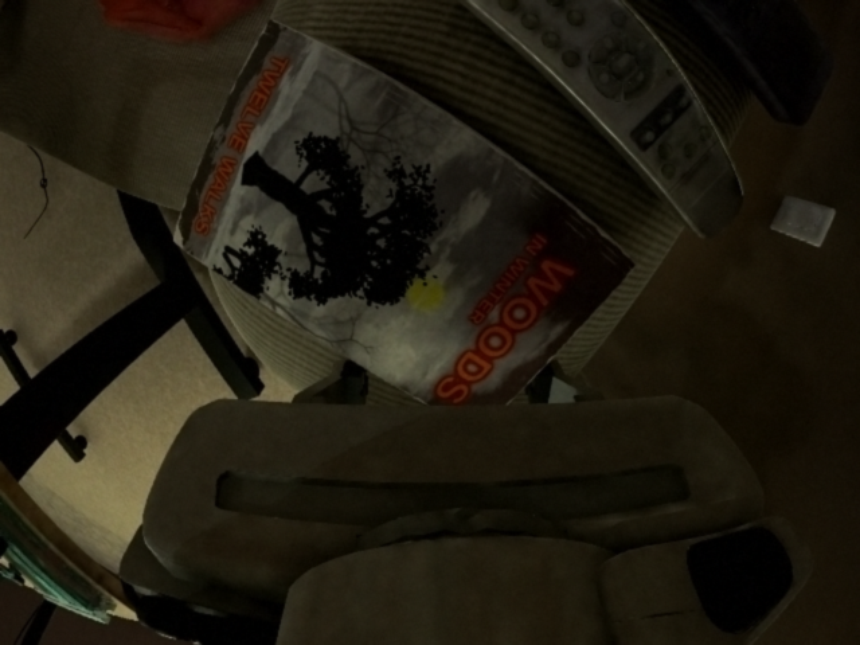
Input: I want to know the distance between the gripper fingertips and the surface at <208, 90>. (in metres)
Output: 0.437 metres
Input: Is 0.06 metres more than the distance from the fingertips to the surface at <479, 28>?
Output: Nope
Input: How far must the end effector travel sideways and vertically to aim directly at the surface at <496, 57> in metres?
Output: Right 0.019 metres, then up 0.143 metres
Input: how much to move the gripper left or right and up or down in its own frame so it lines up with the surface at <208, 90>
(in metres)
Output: Left 0.269 metres, then up 0.195 metres
